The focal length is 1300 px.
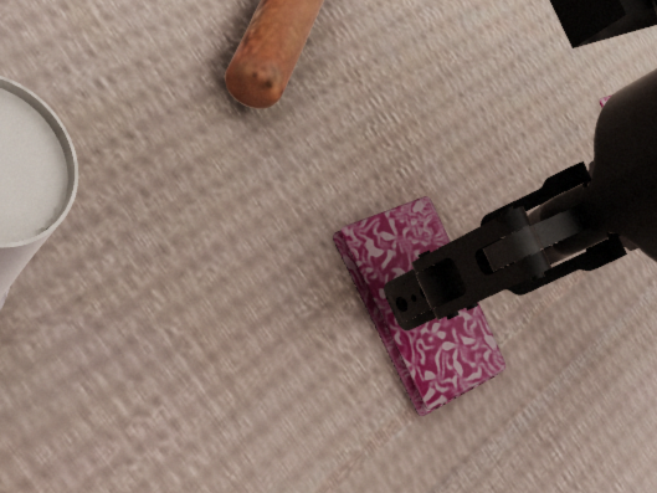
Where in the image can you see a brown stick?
(270, 41)

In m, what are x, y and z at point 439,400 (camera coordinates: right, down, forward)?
(0.047, 0.066, 0.556)

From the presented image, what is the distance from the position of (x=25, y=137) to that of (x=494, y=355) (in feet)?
0.91

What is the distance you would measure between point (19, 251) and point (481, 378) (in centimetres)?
26.9

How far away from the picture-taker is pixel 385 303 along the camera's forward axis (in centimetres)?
55.7

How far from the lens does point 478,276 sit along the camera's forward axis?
466 millimetres

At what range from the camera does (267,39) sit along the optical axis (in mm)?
543

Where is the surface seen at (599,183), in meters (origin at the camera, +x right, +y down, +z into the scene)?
(0.096, -0.022, 0.456)

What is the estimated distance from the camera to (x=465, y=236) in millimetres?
466

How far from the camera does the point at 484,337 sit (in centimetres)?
58.5

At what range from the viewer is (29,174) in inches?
14.63

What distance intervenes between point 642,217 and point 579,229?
0.03 metres

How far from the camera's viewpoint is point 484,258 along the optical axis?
0.47 metres

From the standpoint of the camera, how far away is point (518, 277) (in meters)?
0.45

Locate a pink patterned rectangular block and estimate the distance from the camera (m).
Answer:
[350,262], 0.558 m

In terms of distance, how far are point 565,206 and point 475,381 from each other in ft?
0.44
